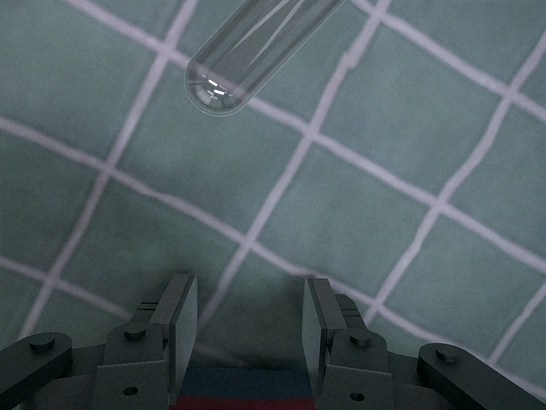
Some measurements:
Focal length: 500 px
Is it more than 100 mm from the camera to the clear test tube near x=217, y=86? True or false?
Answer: true
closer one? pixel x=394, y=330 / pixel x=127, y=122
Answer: pixel x=127, y=122
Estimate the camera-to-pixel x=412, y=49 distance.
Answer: approximately 149 mm
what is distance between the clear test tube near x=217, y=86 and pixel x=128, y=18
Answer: approximately 36 mm
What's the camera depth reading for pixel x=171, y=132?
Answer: approximately 150 mm
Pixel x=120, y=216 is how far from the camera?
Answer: approximately 155 mm
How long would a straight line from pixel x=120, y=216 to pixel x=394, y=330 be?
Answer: approximately 98 mm
